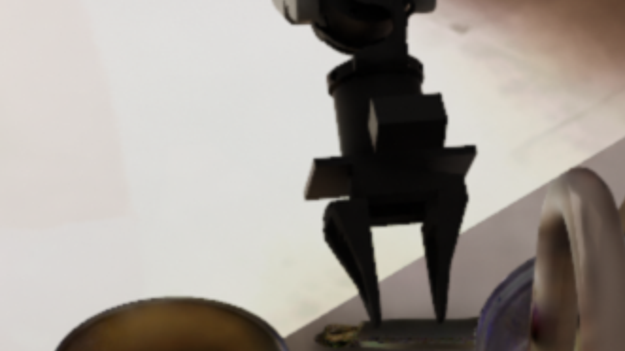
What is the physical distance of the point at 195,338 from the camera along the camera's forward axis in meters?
1.491

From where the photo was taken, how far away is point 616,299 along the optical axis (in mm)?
869

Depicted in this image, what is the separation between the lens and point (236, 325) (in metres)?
1.472

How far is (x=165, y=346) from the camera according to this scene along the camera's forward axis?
1.493 m

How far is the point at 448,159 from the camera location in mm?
1370

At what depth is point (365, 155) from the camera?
1.358m
